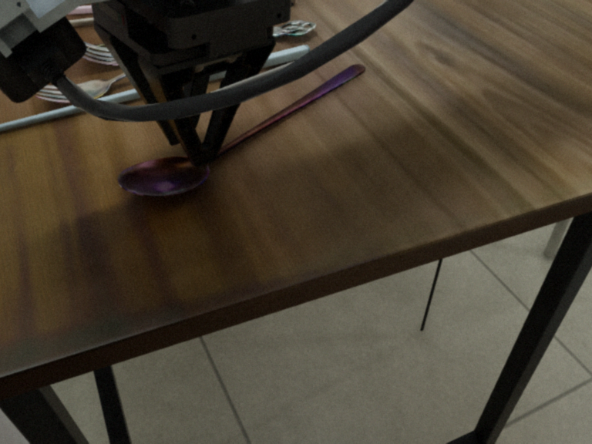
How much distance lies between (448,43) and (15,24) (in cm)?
31.4

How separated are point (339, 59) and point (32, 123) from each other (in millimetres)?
221

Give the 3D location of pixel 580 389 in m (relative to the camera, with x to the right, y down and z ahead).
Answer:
(0.498, 0.294, 1.042)

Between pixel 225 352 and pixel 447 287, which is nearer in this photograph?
pixel 225 352

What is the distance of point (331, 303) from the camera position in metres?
1.18

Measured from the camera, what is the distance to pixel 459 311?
115.9cm

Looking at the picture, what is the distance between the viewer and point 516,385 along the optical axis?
71.7cm

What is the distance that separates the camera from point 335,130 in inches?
14.46

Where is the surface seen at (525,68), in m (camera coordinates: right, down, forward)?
(0.158, -0.106, 0.410)

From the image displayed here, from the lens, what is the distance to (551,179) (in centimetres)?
33.2

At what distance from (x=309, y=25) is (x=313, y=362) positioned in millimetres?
757

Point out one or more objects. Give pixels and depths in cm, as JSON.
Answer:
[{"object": "dark purple spoon", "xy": [149, 180], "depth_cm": 32.8}, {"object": "pale blue chopstick", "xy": [18, 123], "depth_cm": 37.5}, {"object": "silver fork", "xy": [277, 31], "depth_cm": 44.6}]

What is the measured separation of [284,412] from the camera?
40.01 inches

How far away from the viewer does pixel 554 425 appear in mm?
997

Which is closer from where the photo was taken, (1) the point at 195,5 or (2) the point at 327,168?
(1) the point at 195,5

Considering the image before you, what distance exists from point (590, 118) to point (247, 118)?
0.704 ft

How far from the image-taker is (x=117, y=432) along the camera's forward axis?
724 mm

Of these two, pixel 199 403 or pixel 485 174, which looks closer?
pixel 485 174
